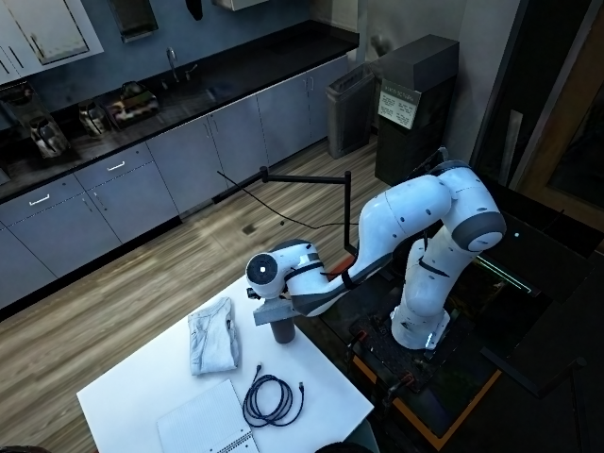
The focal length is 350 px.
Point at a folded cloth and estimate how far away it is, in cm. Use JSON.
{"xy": [205, 332], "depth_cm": 133.5}
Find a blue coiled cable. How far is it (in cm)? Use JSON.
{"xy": [266, 377], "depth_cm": 125.7}
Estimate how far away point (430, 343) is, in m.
1.216
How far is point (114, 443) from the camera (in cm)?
116.0
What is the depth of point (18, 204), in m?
2.035
